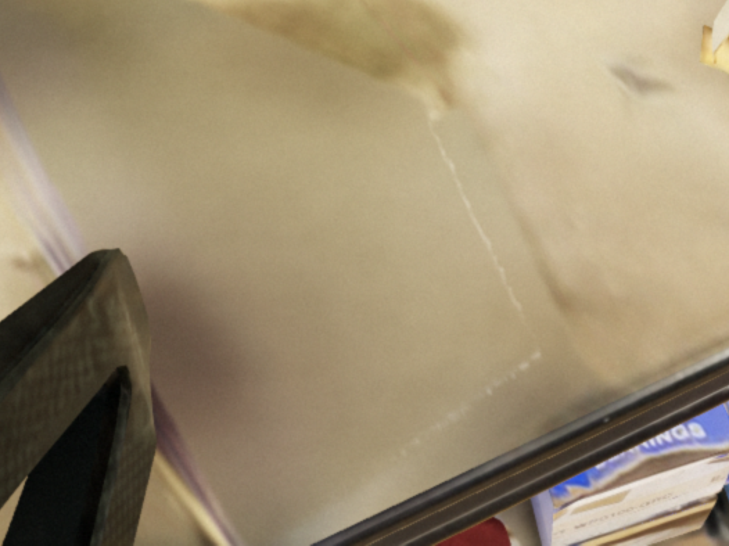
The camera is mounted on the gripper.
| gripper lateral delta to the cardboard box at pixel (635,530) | Right by 5 centimetres |
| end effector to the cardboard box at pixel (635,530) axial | 14 centimetres |
